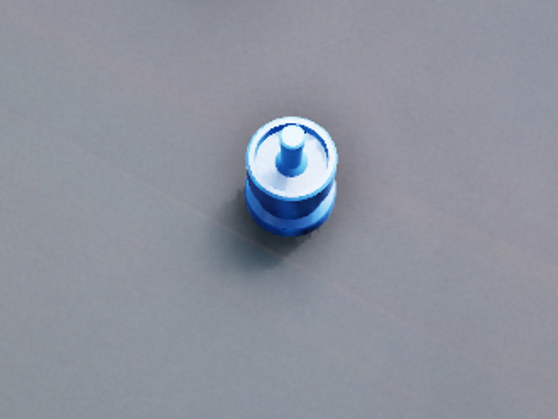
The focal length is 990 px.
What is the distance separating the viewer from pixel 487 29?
16.7 centimetres

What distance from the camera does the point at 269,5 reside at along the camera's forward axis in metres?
0.169

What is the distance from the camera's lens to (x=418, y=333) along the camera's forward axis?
148 mm

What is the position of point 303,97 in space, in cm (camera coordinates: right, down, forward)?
(0.4, -1.8, 16.2)

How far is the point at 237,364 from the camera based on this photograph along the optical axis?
0.480ft

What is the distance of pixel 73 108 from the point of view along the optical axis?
0.531 ft

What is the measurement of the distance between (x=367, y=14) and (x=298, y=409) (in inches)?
2.66

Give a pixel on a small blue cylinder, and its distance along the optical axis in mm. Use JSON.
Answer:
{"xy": [289, 196], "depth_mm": 140}

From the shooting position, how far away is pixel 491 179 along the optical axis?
0.516 feet

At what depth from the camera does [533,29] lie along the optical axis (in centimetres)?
16.7

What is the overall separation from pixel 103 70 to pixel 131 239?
30mm

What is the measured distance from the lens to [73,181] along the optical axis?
15.7 centimetres

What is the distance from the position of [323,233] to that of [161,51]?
0.137ft

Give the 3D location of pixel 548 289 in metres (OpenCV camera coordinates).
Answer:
(0.041, 0.012, 0.151)

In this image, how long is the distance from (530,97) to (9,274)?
0.288 ft
